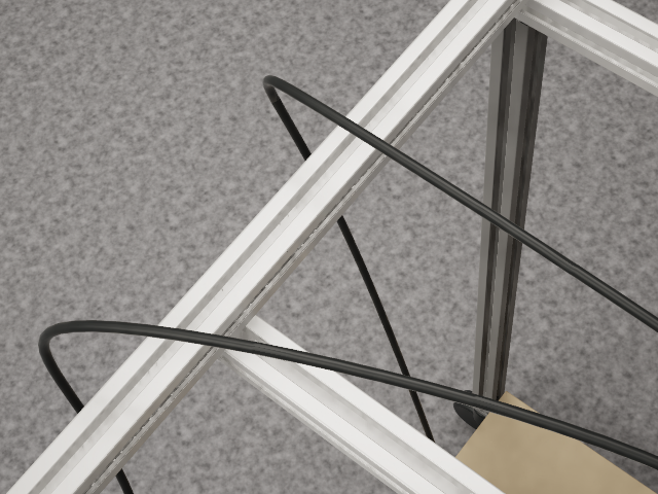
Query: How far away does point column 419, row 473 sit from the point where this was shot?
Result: approximately 17.7 inches
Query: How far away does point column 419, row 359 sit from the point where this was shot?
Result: approximately 44.5 inches
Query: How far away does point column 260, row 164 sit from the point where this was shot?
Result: approximately 48.9 inches
